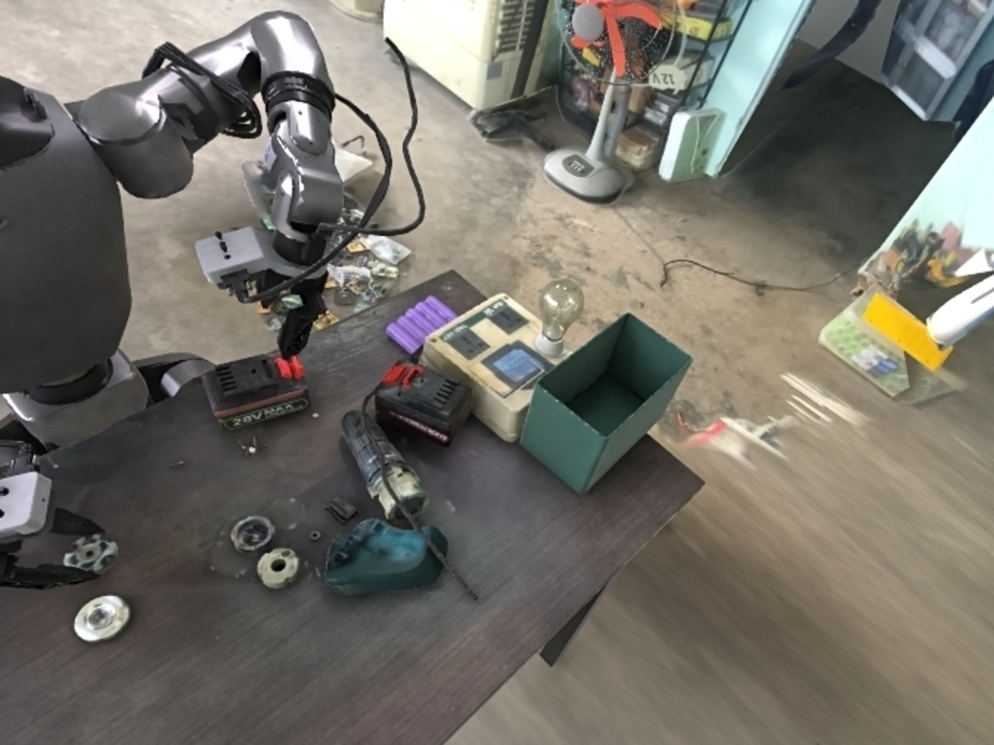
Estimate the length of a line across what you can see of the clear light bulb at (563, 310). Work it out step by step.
Real size ≈ 5.5 cm
Opposite edges: (539, 310), (582, 310)
Size in pixels = 582 - 539 = 43 px
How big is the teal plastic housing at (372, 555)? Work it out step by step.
Real size ≈ 11.0 cm
Opposite edges: (327, 559), (431, 550)
Size in pixels = sqrt((431 - 327)^2 + (559 - 550)^2) = 104 px
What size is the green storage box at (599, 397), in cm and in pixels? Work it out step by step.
Real size ≈ 23.3 cm
Opposite edges: (538, 459), (662, 335)
Size in pixels = sqrt((662 - 538)^2 + (459 - 335)^2) = 175 px
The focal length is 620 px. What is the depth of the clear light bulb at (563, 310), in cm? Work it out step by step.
Depth = focal length * real size / size in pixels = 620 * 5.5 / 43 = 79.3 cm
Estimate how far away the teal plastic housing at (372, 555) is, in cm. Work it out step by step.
Depth = focal length * real size / size in pixels = 620 * 11.0 / 104 = 65.6 cm
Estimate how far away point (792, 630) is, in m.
1.572
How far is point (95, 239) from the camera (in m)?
0.568
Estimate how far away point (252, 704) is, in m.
0.577
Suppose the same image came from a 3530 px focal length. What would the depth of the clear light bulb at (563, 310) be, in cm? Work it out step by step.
Depth = focal length * real size / size in pixels = 3530 * 5.5 / 43 = 451.5 cm
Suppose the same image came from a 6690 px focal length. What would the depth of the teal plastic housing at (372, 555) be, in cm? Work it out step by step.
Depth = focal length * real size / size in pixels = 6690 * 11.0 / 104 = 707.6 cm
